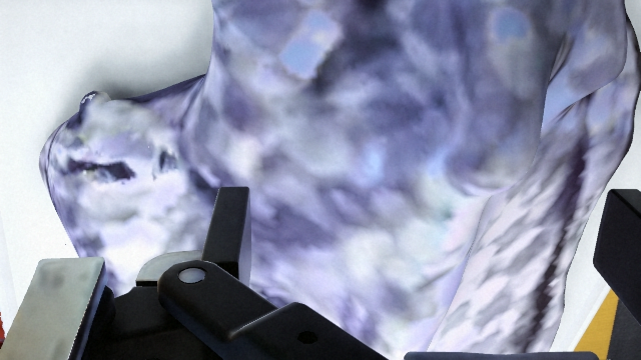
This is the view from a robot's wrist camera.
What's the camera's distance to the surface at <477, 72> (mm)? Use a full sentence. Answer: The surface at <477, 72> lies at roughly 135 mm from the camera.
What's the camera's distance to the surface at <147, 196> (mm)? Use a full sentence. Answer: The surface at <147, 196> has a depth from the camera of 205 mm.
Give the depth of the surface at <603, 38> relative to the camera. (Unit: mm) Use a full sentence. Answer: The surface at <603, 38> has a depth from the camera of 156 mm.
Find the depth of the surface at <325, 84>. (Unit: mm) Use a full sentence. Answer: From the viewpoint of this photo, the surface at <325, 84> is 161 mm away.
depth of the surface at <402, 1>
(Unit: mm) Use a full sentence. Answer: Seen from the camera, the surface at <402, 1> lies at a depth of 152 mm.
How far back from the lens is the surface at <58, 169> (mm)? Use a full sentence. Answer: As far as I can tell, the surface at <58, 169> is 210 mm from the camera.
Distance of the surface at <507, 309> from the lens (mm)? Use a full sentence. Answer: The picture puts the surface at <507, 309> at a depth of 272 mm.
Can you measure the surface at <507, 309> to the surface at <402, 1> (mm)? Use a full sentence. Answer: As the crow flies, the surface at <507, 309> to the surface at <402, 1> is 164 mm.
